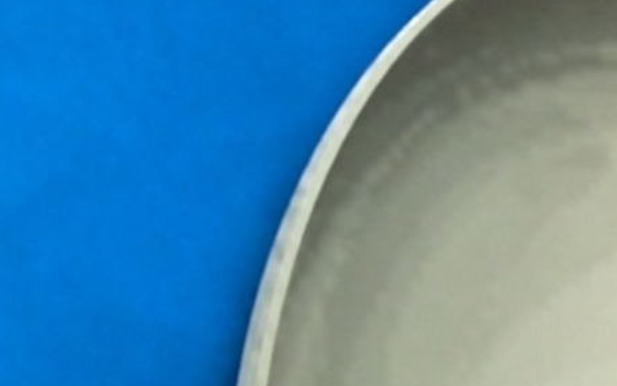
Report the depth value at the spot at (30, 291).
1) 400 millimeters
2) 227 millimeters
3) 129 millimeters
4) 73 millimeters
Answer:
3
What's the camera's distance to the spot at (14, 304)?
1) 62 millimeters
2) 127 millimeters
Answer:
2
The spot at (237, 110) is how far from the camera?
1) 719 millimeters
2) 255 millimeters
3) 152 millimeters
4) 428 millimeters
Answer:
3
